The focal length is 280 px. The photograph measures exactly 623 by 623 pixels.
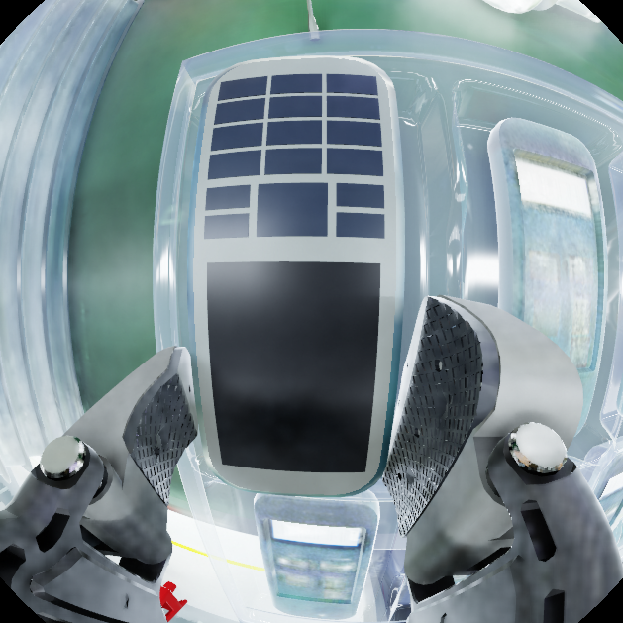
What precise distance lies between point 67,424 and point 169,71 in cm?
21.0

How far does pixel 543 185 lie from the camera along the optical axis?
7.0cm

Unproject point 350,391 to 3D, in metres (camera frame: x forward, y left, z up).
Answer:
(0.065, -0.009, -0.019)

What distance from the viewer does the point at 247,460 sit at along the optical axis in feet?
0.225

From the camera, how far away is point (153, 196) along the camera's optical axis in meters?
0.106

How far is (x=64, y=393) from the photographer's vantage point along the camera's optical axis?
0.384ft

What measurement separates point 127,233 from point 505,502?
0.151 metres

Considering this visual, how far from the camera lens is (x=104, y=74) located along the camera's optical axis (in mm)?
103

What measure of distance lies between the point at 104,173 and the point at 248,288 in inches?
5.00

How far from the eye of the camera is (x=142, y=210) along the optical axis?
10.7 cm

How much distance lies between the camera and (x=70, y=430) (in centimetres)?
3.7

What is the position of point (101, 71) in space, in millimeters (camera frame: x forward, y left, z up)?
(101, 140, 160)

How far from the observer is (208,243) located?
6.2 cm

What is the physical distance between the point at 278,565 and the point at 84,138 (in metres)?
0.263

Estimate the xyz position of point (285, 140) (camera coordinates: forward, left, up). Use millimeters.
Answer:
(58, 6, 41)

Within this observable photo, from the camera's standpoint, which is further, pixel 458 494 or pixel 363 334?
pixel 363 334

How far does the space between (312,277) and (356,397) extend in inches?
1.19

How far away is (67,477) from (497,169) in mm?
128

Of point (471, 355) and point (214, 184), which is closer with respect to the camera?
point (471, 355)

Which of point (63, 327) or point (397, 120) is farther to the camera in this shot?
point (63, 327)

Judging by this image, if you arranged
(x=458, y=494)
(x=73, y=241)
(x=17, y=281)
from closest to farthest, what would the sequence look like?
1. (x=458, y=494)
2. (x=17, y=281)
3. (x=73, y=241)

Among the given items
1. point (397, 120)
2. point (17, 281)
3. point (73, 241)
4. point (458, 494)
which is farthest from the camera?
point (73, 241)

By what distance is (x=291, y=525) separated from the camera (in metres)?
0.098
